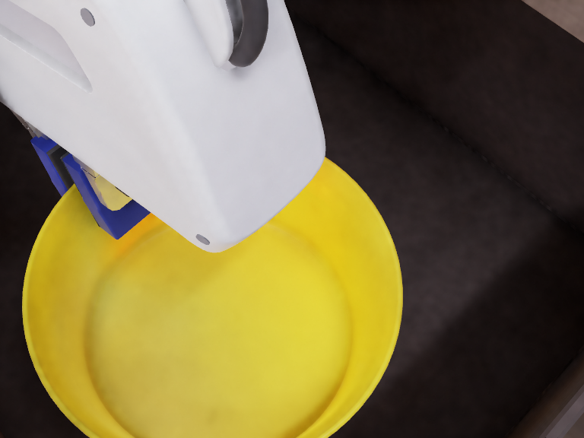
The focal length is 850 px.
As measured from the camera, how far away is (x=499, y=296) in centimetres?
42.2

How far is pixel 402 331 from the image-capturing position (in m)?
0.41

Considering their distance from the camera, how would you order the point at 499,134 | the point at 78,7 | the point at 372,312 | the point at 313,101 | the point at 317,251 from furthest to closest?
the point at 499,134
the point at 317,251
the point at 372,312
the point at 313,101
the point at 78,7

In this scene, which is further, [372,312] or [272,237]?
[272,237]

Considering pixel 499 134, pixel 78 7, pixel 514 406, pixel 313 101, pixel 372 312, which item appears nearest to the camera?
pixel 78 7

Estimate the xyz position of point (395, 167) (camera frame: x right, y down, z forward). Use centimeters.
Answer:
(5.5, -2.7, 45.6)

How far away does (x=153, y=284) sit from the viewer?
0.31 meters

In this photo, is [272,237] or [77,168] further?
[272,237]

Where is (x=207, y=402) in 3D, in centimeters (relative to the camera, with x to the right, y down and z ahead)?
(-2.9, 6.2, 28.9)

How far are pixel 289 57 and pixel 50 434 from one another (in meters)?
0.27

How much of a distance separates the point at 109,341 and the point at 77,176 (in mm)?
67

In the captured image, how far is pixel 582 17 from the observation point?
0.23 metres

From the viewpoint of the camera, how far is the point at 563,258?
43.3 cm

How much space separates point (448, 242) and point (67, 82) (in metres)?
0.29

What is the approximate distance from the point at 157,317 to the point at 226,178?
5.68 inches

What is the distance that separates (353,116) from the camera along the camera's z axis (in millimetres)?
470

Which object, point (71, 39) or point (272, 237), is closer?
point (71, 39)

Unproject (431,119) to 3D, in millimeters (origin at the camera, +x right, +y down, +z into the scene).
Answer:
(77, -55, 471)

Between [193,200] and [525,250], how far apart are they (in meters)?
0.30

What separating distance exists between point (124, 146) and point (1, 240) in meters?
0.28

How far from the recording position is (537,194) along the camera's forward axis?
1.464ft

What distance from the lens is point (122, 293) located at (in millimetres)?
306

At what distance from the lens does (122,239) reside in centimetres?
30.8
